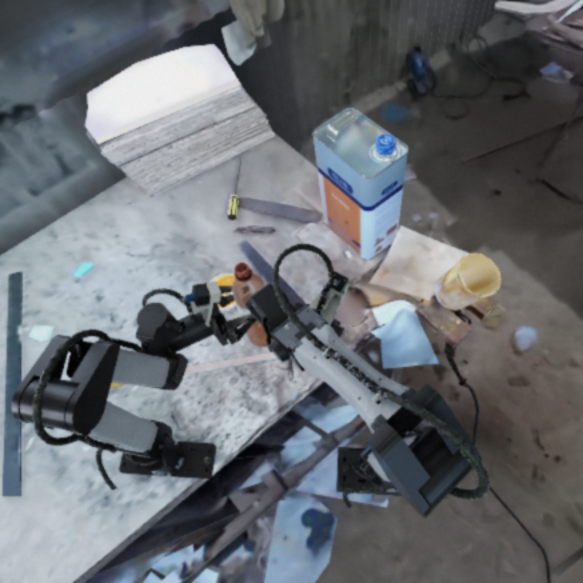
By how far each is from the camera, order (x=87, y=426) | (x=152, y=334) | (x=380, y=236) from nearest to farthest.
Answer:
(x=87, y=426)
(x=152, y=334)
(x=380, y=236)

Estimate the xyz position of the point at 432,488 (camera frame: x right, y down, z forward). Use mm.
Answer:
(151, 211, 438)

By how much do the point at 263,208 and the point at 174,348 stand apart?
514 millimetres

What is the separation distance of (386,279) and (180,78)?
0.81m

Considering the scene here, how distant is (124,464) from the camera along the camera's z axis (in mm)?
896

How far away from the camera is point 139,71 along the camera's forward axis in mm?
1262

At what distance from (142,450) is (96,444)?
10.5 cm

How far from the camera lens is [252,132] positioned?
1.29 m

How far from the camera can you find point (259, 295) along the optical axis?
2.180 ft

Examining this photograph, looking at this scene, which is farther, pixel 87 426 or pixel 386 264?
pixel 386 264

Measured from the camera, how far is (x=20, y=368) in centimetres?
106.4

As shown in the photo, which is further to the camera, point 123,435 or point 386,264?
point 386,264

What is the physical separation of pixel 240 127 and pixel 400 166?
609 millimetres

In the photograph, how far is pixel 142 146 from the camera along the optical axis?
3.859 feet

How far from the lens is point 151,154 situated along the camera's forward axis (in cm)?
120.2

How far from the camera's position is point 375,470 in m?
0.67

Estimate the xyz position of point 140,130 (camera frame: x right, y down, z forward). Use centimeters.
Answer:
(-39.6, -42.5, 114.8)

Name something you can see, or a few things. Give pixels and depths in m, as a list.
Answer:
- flat grey bar (266, 206): 1.190 m
- beige square sheet (416, 259): 1.016 m
- long flat stick (234, 360): 0.983 m
- light blue rag (403, 327): 1.032 m
- large glue tin (372, 211): 0.885 m
- long dark strip (14, 480): 0.930 m
